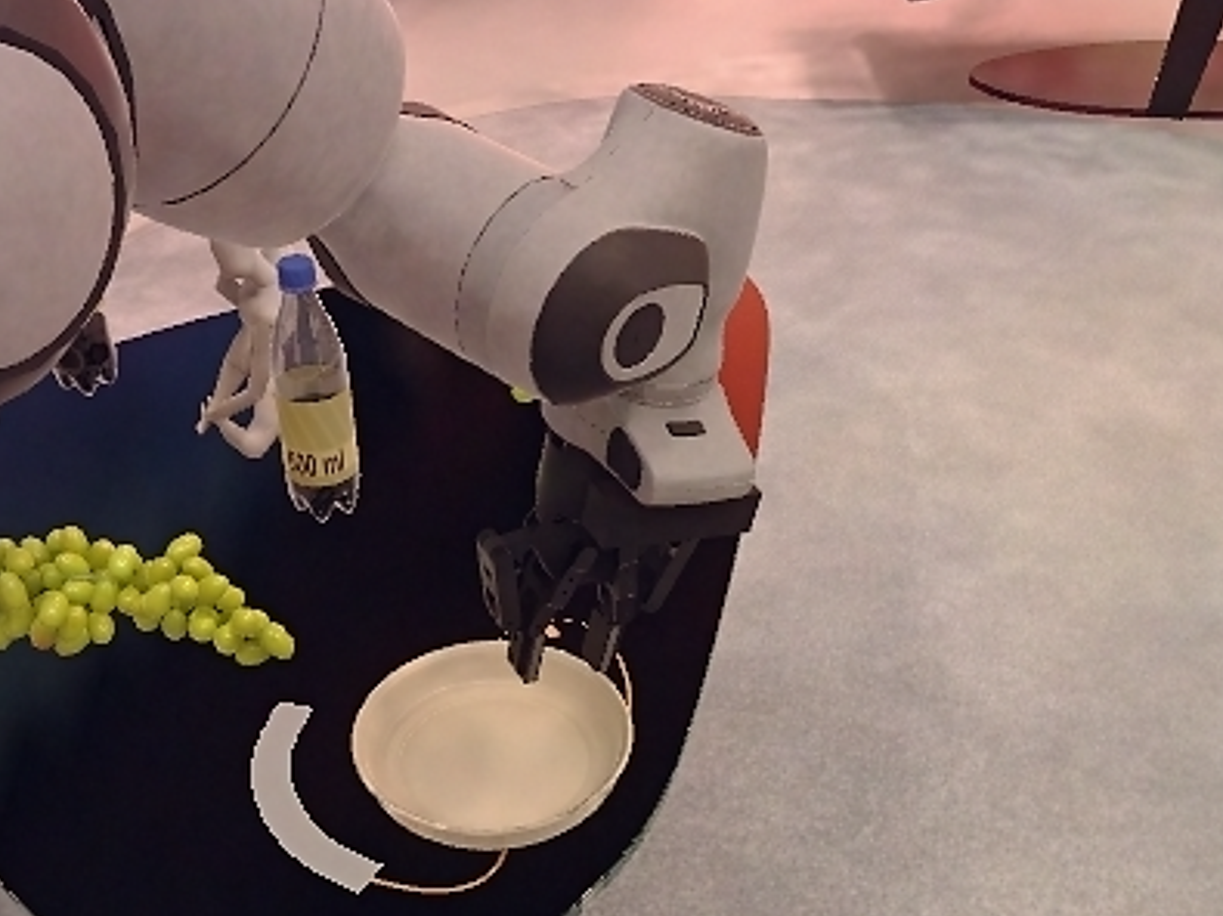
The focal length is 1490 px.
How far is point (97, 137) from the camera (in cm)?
32.2
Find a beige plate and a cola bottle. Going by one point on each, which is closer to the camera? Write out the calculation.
Beige plate: at (444, 734), depth ≈ 109.5 cm
Cola bottle: at (329, 419), depth ≈ 124.9 cm
Depths: 109.5 < 124.9
Answer: beige plate
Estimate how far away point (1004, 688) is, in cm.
170.0
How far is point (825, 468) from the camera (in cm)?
205.8
